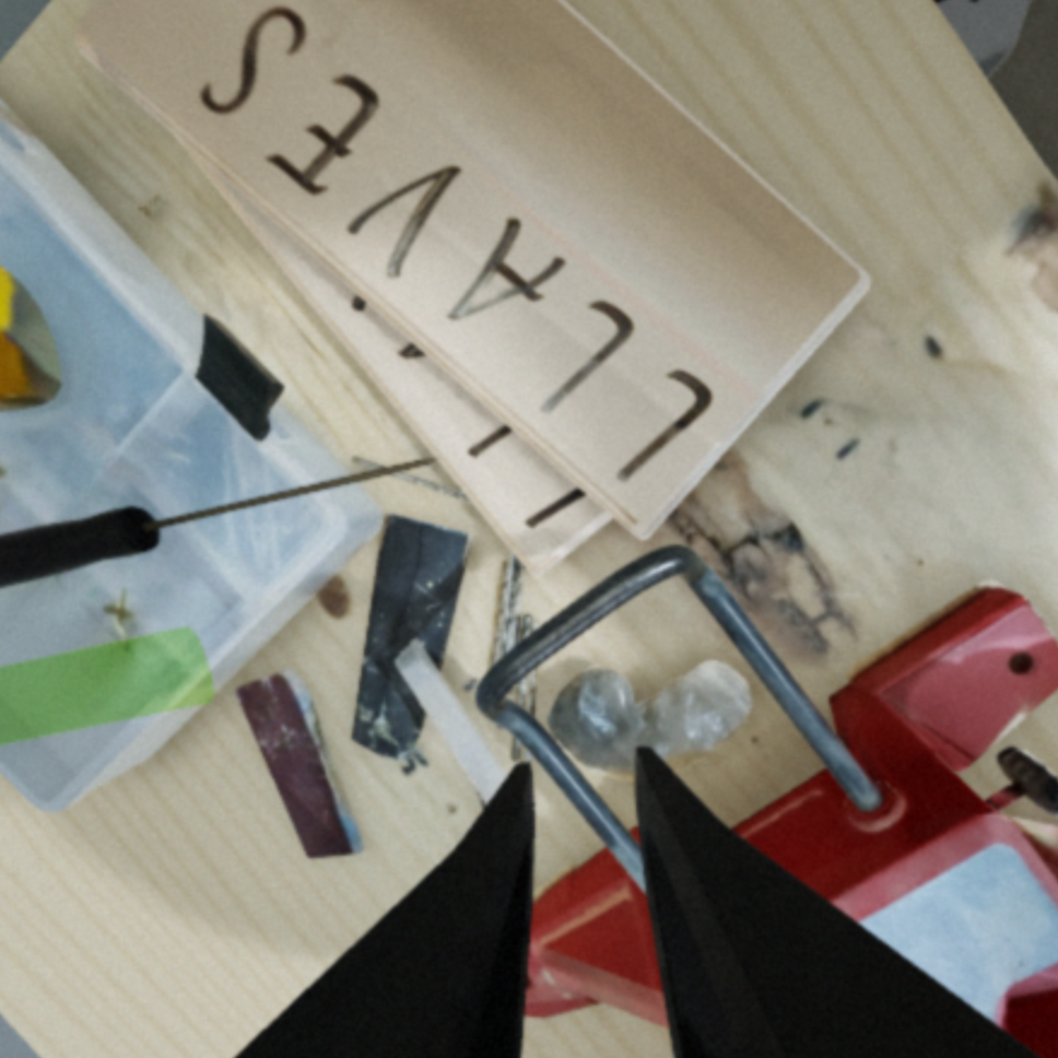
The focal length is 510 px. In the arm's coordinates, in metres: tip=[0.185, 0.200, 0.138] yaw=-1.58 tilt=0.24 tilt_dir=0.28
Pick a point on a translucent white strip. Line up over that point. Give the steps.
Translucent white strip: pixel (422, 683)
Where the gripper would land: (595, 623)
Gap right in the image ≈ -0.082 m
Gap up in the image ≈ -0.023 m
Image right, in the arm's axes = (cos(yaw), sin(yaw)) = (cos(-1.58), sin(-1.58)) = (-0.009, -1.000)
Image up, in the arm's axes = (-sin(yaw), cos(yaw)) = (1.000, -0.009)
Move = gap right × image right + gap up × image up = -0.082 × (-0.009, -1.000) + (-0.023) × (1.000, -0.009) = (-0.022, 0.082) m
Target = tip + move = (0.185, 0.200) + (-0.022, 0.082) = (0.163, 0.282) m
Distance to move = √((-0.022)² + 0.082²) = 0.085 m
Lined up before the move (within 0.02 m)? 0.085 ≥ 0.02, so no
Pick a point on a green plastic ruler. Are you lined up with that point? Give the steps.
Green plastic ruler: pixel (73, 692)
Where the gripper would land: (595, 623)
Gap right in the image ≈ -0.223 m
Gap up in the image ≈ -0.013 m
Image right, in the arm's axes = (cos(yaw), sin(yaw)) = (cos(-1.58), sin(-1.58)) = (-0.009, -1.000)
Image up, in the arm's axes = (-sin(yaw), cos(yaw)) = (1.000, -0.009)
Move = gap right × image right + gap up × image up = -0.223 × (-0.009, -1.000) + (-0.013) × (1.000, -0.009) = (-0.011, 0.223) m
Target = tip + move = (0.185, 0.200) + (-0.011, 0.223) = (0.174, 0.423) m
Distance to move = √((-0.011)² + 0.223²) = 0.223 m
Lined up (within 0.02 m)? 0.223 ≥ 0.02, so no
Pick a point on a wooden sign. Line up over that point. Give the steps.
Wooden sign: pixel (490, 160)
Where the gripper would land: (595, 623)
Gap right in the image ≈ -0.032 m
Gap up in the image ≈ 0.185 m
Image right, in the arm's axes = (cos(yaw), sin(yaw)) = (cos(-1.58), sin(-1.58)) = (-0.009, -1.000)
Image up, in the arm's axes = (-sin(yaw), cos(yaw)) = (1.000, -0.009)
Move = gap right × image right + gap up × image up = -0.032 × (-0.009, -1.000) + 0.185 × (1.000, -0.009) = (0.185, 0.030) m
Target = tip + move = (0.185, 0.200) + (0.185, 0.030) = (0.370, 0.230) m
Distance to move = √(0.185² + 0.030²) = 0.187 m
Lined up before the move (within 0.02 m)? 0.187 ≥ 0.02, so no
